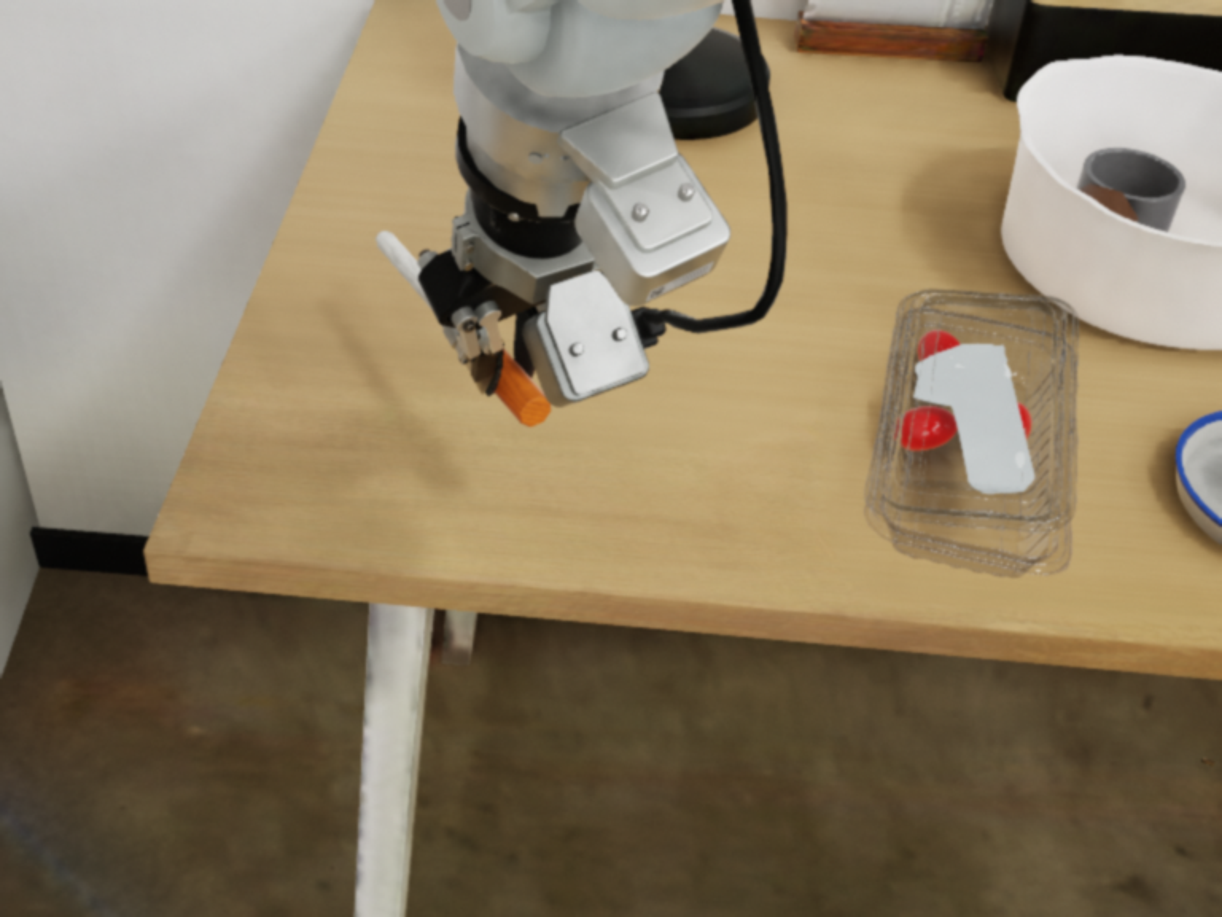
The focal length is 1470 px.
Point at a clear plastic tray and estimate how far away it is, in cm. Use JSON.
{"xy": [985, 366], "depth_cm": 81.8}
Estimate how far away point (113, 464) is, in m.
1.599
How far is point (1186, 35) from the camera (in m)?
1.106
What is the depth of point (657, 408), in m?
0.837
